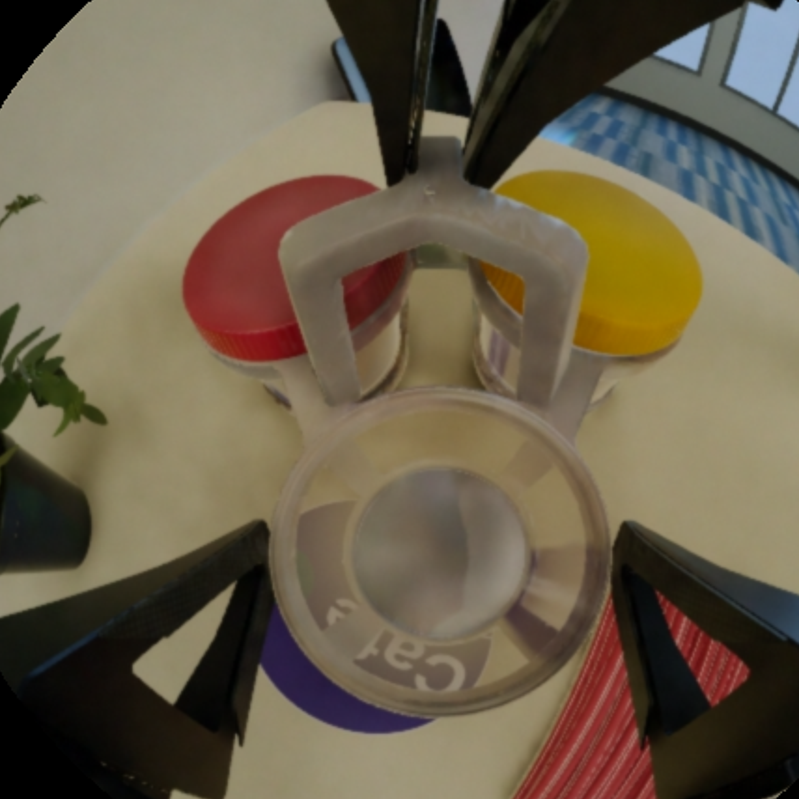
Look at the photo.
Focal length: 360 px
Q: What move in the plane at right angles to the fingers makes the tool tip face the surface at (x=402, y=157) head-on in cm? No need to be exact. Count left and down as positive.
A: 1, -9
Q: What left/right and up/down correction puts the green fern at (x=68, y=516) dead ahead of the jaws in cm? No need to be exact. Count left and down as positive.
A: 23, 5
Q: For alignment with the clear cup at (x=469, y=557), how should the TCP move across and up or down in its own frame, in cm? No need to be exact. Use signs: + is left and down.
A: -1, 5
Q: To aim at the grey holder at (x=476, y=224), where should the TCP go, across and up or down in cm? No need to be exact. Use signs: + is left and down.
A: -1, -8
